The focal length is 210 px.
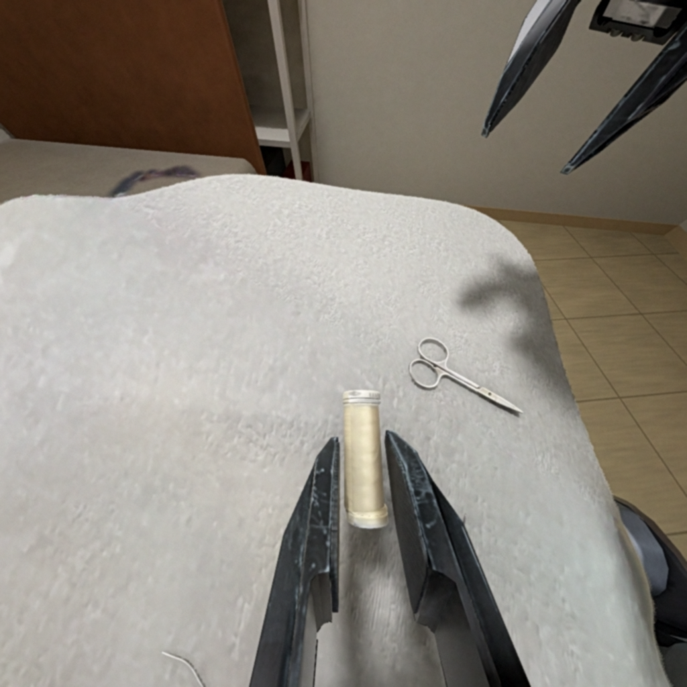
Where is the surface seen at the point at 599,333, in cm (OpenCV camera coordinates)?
(135.5, -5.1, 113.0)

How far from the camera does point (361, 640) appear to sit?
4.72 inches

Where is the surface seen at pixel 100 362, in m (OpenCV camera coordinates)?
(-0.181, 0.014, 0.159)

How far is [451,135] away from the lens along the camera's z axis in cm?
121.7

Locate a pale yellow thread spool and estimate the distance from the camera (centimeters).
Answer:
[360, 514], 8.0 centimeters

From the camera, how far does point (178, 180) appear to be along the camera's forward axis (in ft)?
2.509

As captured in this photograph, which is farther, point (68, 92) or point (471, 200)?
point (471, 200)

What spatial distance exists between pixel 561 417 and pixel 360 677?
19.9cm

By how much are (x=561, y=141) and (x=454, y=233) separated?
69.86 inches

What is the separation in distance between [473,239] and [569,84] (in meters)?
1.667

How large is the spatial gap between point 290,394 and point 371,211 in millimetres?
195

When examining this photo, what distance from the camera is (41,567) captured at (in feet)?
0.422

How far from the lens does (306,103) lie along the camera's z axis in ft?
3.863

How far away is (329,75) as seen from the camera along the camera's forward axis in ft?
3.541

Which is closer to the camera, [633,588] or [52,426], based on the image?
[633,588]

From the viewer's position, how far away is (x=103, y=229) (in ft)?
0.596

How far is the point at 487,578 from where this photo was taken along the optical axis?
0.125 m

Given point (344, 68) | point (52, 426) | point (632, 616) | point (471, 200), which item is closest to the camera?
point (632, 616)

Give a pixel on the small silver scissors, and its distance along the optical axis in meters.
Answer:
(492, 394), 0.153 meters
